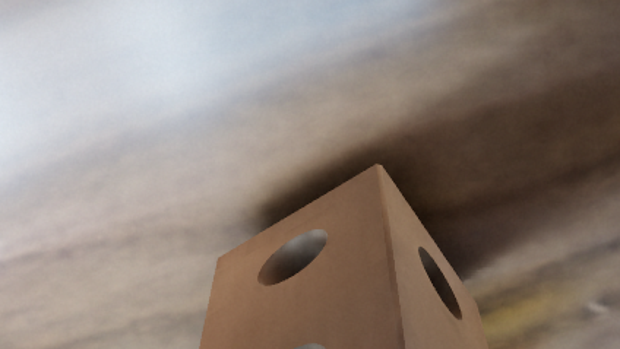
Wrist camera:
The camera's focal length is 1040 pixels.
What is the distance between the camera and the surface at (512, 148)? 16.4cm
What is the distance between the camera and the surface at (392, 291)? 11.9cm
What is the distance between the camera and the surface at (477, 13)? 15.6cm
What is the distance between the camera and the surface at (272, 273)? 14.9cm
